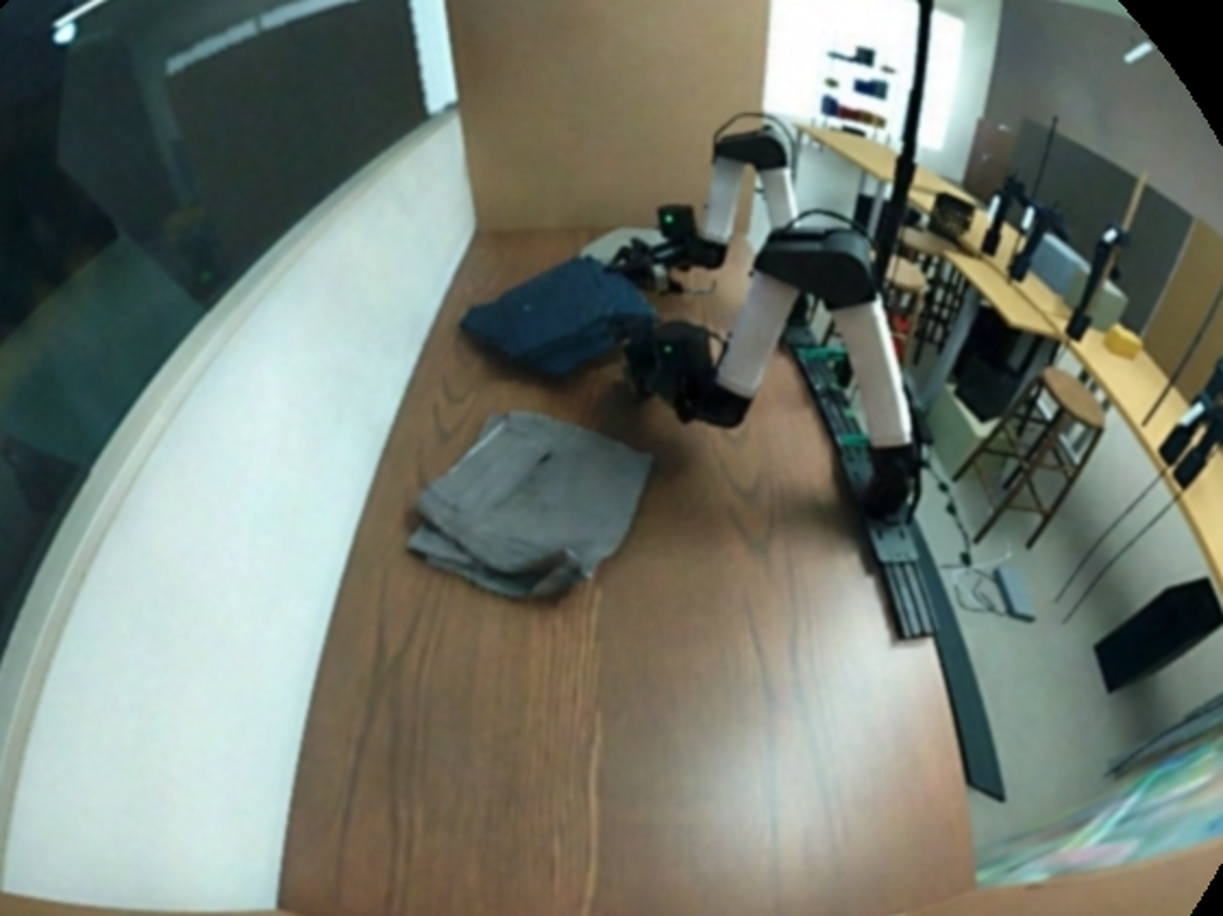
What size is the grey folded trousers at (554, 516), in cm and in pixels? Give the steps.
Real size ≈ 26.7 cm
Edge pixels: (446, 476), (621, 541)
Size in the image = √((621 − 446)² + (541 − 476)²) = 187 px
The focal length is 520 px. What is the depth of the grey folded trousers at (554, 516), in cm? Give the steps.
Depth = focal length × real size ÷ size in the image = 520 × 26.7 ÷ 187 = 74.2 cm
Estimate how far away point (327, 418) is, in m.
0.628
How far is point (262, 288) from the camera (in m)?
0.451
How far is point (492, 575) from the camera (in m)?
0.655
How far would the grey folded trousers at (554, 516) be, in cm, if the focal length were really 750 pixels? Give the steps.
Depth = focal length × real size ÷ size in the image = 750 × 26.7 ÷ 187 = 107.1 cm
